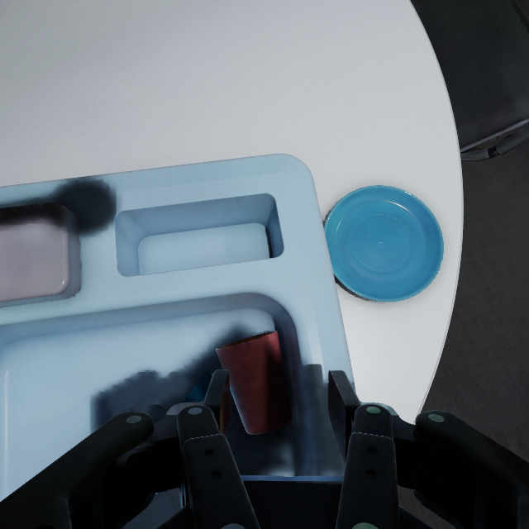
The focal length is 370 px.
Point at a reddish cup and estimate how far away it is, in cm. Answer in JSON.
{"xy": [267, 397], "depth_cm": 21.8}
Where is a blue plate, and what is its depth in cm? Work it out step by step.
Location: (391, 259)
Opposite edges: (373, 185), (398, 301)
Size in pixels = sqrt((398 - 373)**2 + (301 - 185)**2) = 119 px
Physical size ~ 9.9 cm
Distance = focal length * physical size / size in pixels = 370 * 9.9 / 119 = 30.8 cm
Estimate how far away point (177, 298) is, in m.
0.205
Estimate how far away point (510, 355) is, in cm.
133.6
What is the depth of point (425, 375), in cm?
29.3
